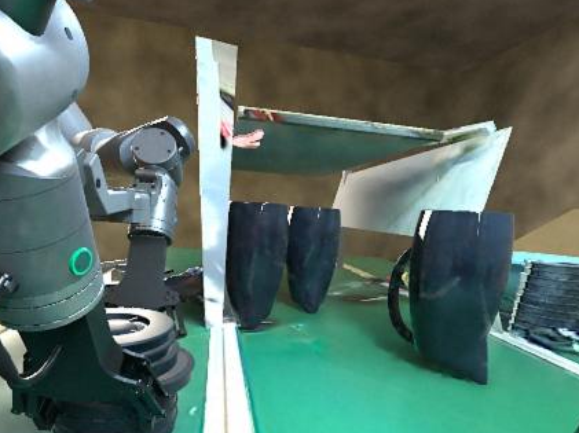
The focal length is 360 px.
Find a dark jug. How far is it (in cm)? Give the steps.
Pixel: (472, 298)
Edges: (432, 362), (463, 210)
Apparent size = √((463 - 432)² + (362 - 210)²) = 155 px
True size ≈ 21.5 cm
Distance from the camera = focal length · true size / apparent size = 360 · 21.5 / 155 = 49.9 cm
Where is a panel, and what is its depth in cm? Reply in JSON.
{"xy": [378, 200], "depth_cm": 106.5}
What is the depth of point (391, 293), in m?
0.597
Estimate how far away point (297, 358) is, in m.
0.538
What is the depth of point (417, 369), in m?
0.523
